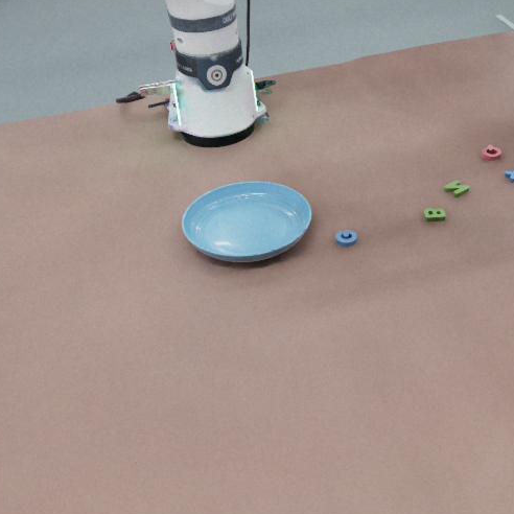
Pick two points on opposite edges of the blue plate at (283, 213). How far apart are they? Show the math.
True size ≈ 19.6 cm
Opposite edges: (182, 222), (310, 222)
Apparent size = 310 − 182 = 128 px
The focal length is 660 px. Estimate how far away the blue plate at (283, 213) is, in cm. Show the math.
Depth = focal length × true size / apparent size = 660 × 19.6 / 128 = 101.1 cm
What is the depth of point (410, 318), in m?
0.874
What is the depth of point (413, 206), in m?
1.051
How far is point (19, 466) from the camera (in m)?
0.748
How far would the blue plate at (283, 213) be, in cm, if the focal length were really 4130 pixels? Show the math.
Depth = focal length × true size / apparent size = 4130 × 19.6 / 128 = 632.4 cm
